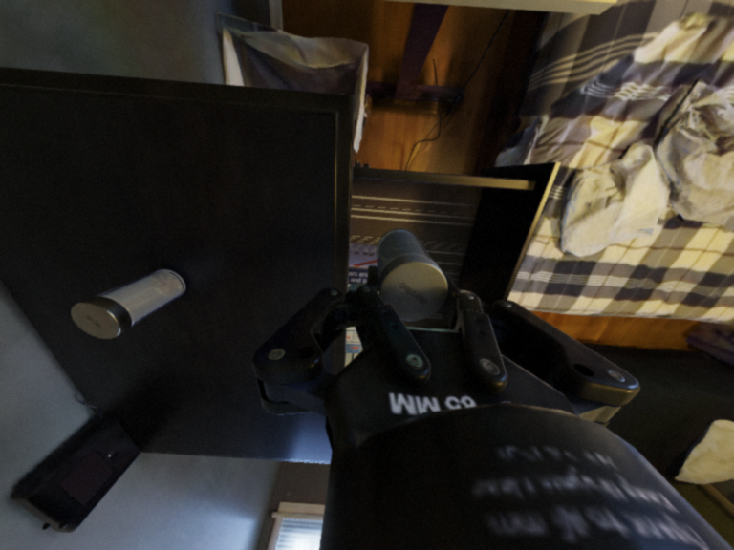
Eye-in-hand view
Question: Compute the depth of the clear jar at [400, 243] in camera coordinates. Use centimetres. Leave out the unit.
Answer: 16

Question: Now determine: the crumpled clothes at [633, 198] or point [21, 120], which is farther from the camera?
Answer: crumpled clothes at [633, 198]

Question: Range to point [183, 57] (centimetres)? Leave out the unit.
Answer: 56

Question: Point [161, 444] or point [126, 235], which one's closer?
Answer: point [126, 235]

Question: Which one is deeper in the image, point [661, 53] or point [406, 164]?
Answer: point [406, 164]

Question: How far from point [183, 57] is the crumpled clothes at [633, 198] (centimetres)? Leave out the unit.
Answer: 140

